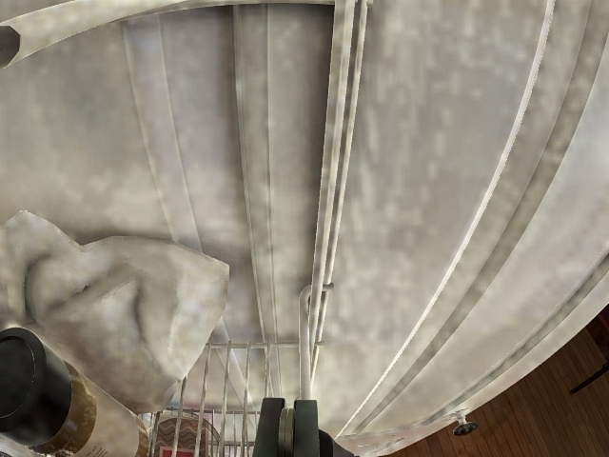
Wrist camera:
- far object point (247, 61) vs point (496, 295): point (496, 295)
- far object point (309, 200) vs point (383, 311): point (383, 311)
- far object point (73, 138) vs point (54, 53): point (73, 138)
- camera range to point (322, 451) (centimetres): 10
